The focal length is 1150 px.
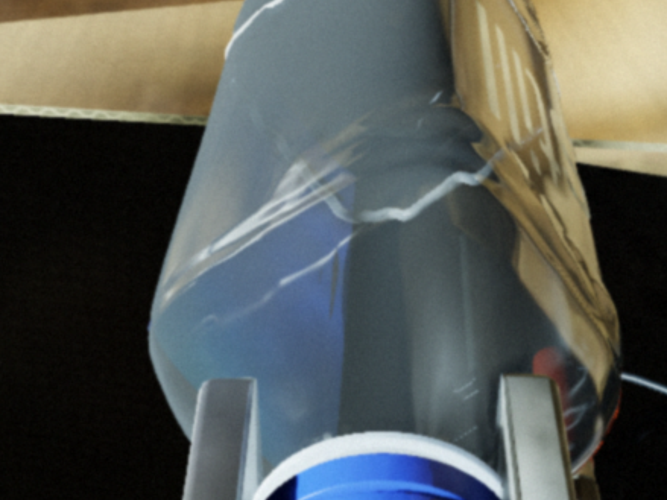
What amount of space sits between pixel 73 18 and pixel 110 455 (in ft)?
4.204

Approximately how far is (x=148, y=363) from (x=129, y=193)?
273 millimetres

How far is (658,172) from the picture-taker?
691 mm

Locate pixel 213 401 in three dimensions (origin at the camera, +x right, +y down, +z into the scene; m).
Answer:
(-0.014, 0.018, 0.136)

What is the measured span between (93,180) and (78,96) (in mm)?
980

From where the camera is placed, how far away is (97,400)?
153.8cm

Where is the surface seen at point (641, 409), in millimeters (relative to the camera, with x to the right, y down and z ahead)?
(395, 204, 1456)

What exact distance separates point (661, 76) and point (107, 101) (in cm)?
19.1

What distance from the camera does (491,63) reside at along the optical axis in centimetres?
17.8

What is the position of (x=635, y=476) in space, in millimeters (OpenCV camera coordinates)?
(408, 306, 1537)

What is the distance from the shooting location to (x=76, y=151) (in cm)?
128.1

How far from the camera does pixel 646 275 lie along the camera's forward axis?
131.7 centimetres

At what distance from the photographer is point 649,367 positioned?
140.8 cm

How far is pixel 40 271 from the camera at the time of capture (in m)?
1.400

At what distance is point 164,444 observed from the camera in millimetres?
1582

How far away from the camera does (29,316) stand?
4.758 ft
